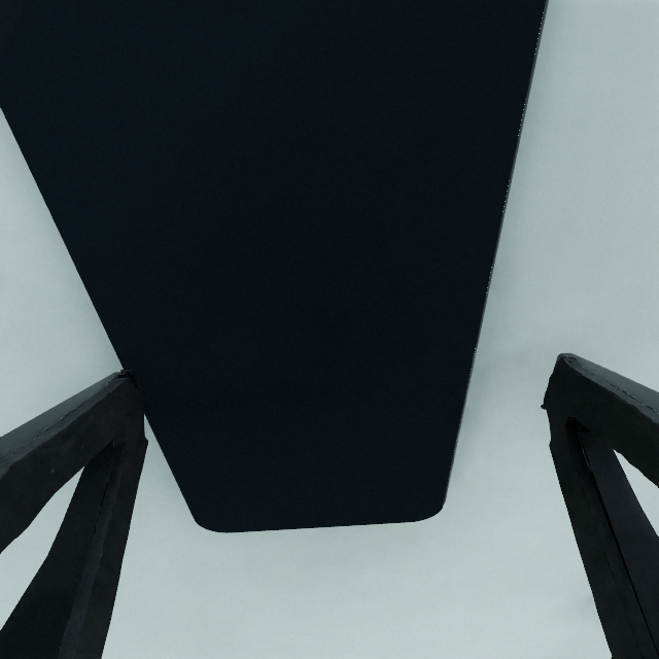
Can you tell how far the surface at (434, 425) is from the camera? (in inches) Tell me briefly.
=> Close to 4.5 inches.
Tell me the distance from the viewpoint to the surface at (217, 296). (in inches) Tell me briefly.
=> Maybe 3.5 inches.
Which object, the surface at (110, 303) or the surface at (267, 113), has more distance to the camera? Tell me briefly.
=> The surface at (110, 303).
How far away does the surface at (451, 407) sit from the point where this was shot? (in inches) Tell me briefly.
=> Looks like 4.4 inches.
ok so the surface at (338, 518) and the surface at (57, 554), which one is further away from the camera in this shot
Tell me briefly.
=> The surface at (338, 518) lies farther out.
